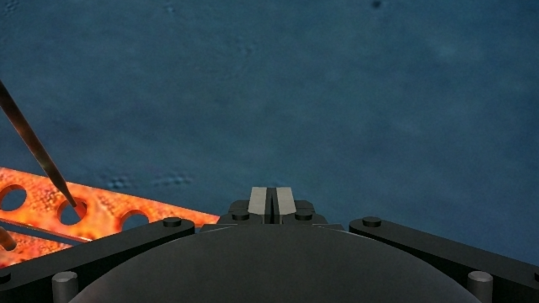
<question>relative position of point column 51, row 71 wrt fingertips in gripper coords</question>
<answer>The end effector reaches point column 51, row 71 with its fingertips after moving 0.144 m left, 0.044 m up and 0.189 m forward.</answer>
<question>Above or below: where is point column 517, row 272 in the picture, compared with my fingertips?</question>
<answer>In the picture, point column 517, row 272 is below the fingertips.</answer>
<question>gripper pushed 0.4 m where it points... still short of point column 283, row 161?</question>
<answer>No.</answer>
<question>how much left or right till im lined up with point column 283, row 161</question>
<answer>Laterally, point column 283, row 161 lies away from the gripper tips by 0.008 m right.</answer>
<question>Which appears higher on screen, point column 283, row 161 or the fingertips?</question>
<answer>Point column 283, row 161 is higher in the picture.</answer>
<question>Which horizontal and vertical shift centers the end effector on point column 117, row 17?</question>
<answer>In the plane normal to the approach direction, the tool must move to align with point column 117, row 17 by 0.107 m left and 0.080 m up.</answer>
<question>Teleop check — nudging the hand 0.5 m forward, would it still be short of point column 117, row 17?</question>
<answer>No.</answer>
